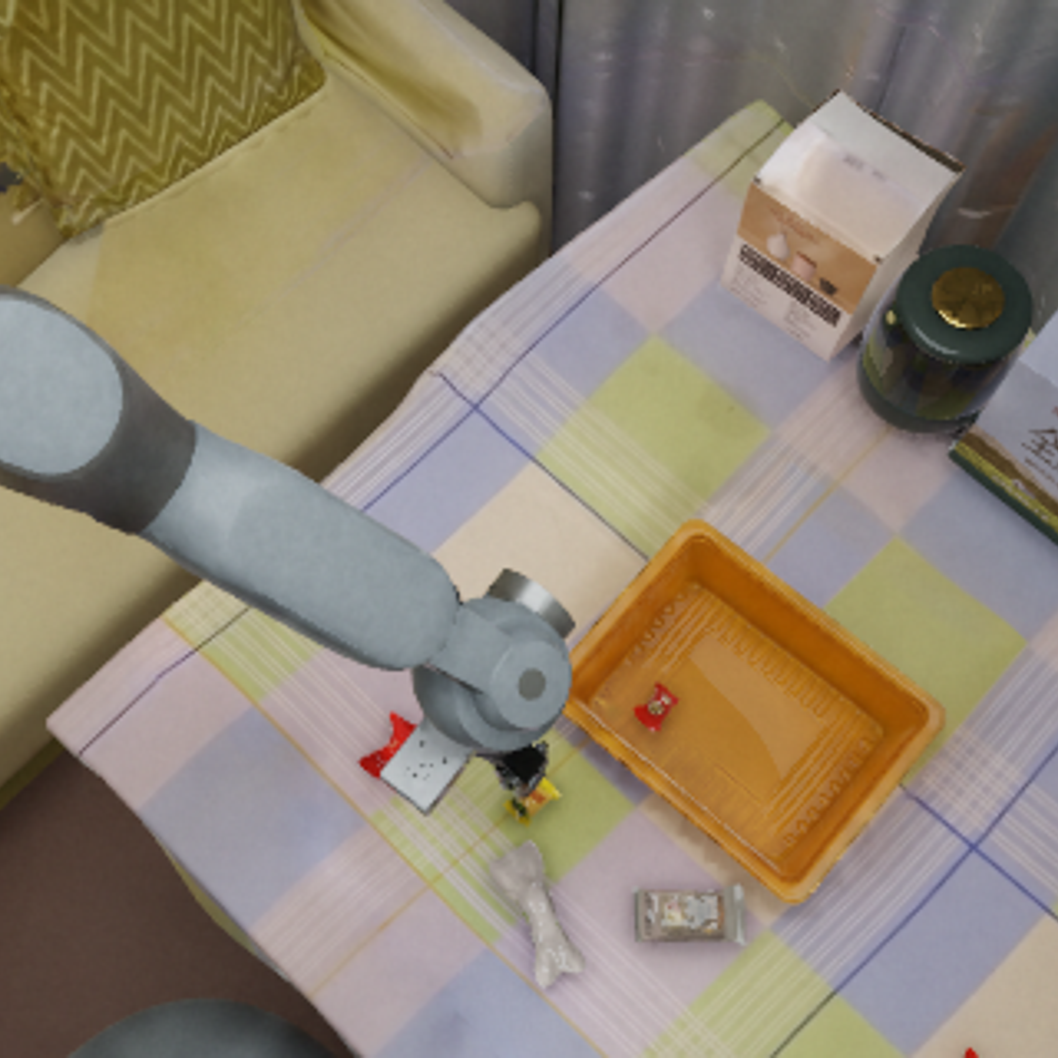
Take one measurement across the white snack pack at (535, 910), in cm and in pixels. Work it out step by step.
Actual span ≈ 10.5 cm
Opposite edges: (509, 850), (562, 971)
Apparent span = √((562 - 509)² + (971 - 850)²) = 132 px
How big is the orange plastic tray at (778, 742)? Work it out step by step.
Actual span ≈ 26.3 cm
Opposite edges: (611, 602), (875, 813)
Apparent span = √((875 - 611)² + (813 - 602)²) = 338 px
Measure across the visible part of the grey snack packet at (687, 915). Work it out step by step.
Actual span ≈ 8.5 cm
Opposite edges: (635, 915), (743, 915)
Apparent span = 743 - 635 = 108 px
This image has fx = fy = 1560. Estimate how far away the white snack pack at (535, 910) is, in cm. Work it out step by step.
Distance from the camera = focal length · actual span / apparent span = 1560 · 10.5 / 132 = 124.1 cm
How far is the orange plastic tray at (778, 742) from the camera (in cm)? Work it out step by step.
Distance from the camera = focal length · actual span / apparent span = 1560 · 26.3 / 338 = 121.4 cm
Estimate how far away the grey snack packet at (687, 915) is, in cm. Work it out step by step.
Distance from the camera = focal length · actual span / apparent span = 1560 · 8.5 / 108 = 122.8 cm
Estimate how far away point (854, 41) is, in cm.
141.3
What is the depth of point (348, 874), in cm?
128.2
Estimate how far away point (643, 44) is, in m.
1.719
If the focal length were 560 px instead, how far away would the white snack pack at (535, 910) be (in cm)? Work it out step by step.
Distance from the camera = focal length · actual span / apparent span = 560 · 10.5 / 132 = 44.5 cm
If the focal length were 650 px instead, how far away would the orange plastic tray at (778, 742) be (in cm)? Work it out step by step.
Distance from the camera = focal length · actual span / apparent span = 650 · 26.3 / 338 = 50.6 cm
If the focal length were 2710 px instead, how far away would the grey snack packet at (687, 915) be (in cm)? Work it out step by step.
Distance from the camera = focal length · actual span / apparent span = 2710 · 8.5 / 108 = 213.3 cm
